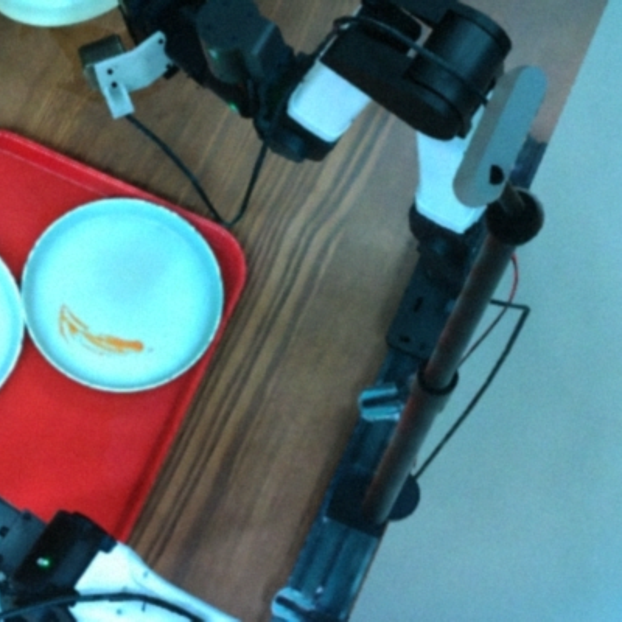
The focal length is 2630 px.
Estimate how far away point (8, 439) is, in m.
2.379
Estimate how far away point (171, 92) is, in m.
2.493
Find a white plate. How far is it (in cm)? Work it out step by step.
Pixel: (98, 325)
Edges: (22, 295), (221, 295)
Span in the image = 221 - 22 = 199 px
Actual span ≈ 18.3 cm
Depth = focal length × actual span / span in the image = 2630 × 18.3 / 199 = 241.9 cm
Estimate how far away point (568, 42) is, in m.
2.548
